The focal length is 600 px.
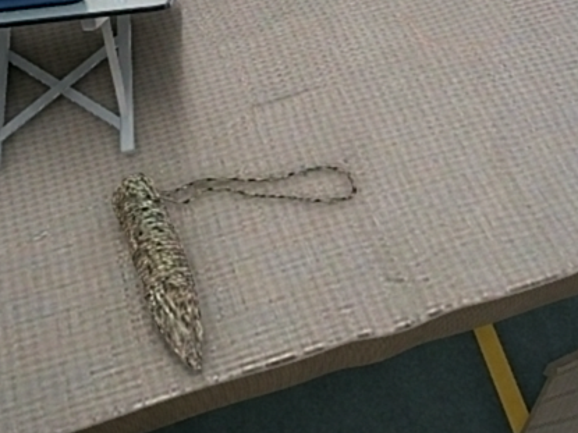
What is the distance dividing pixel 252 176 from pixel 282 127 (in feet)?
0.22

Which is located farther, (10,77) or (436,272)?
(10,77)

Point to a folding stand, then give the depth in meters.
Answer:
(124, 39), 0.682 meters

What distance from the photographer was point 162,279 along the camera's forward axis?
1.723 feet

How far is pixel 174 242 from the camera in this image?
1.799ft

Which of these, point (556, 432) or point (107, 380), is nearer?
point (107, 380)

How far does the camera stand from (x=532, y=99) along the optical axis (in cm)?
66.9

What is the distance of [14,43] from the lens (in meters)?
0.69

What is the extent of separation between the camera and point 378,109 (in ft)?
2.17

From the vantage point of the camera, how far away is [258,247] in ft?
1.93

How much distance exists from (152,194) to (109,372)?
0.547 feet

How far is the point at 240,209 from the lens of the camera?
60.5 centimetres

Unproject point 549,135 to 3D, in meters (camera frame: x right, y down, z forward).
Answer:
(0.281, -0.087, 0.649)

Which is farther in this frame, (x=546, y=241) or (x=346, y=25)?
(x=346, y=25)

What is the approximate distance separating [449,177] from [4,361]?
0.46 m

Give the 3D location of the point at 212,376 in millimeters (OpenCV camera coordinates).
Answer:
(-69, 143, 535)

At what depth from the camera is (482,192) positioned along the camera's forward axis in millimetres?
618

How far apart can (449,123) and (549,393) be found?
30.41 inches
